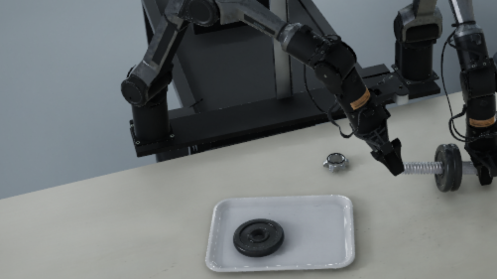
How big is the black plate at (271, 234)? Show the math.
Real size ≈ 9.3 cm
Opposite edges: (233, 237), (284, 237)
Apparent size = 284 − 233 = 51 px
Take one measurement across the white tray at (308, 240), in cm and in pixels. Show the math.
Real size ≈ 26.5 cm
Opposite edges: (209, 235), (354, 231)
Apparent size = √((354 − 209)² + (235 − 231)²) = 145 px
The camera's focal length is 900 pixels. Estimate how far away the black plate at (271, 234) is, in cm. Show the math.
Distance from the camera = focal length × real size ÷ apparent size = 900 × 9.3 ÷ 51 = 164.1 cm
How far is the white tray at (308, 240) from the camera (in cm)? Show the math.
Distance from the camera = focal length × real size ÷ apparent size = 900 × 26.5 ÷ 145 = 164.5 cm
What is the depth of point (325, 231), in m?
1.661
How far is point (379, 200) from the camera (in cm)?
174.4
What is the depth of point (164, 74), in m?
1.809
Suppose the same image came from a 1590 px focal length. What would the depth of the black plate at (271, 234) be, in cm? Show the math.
Distance from the camera = focal length × real size ÷ apparent size = 1590 × 9.3 ÷ 51 = 289.9 cm
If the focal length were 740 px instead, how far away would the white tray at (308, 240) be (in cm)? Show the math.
Distance from the camera = focal length × real size ÷ apparent size = 740 × 26.5 ÷ 145 = 135.2 cm
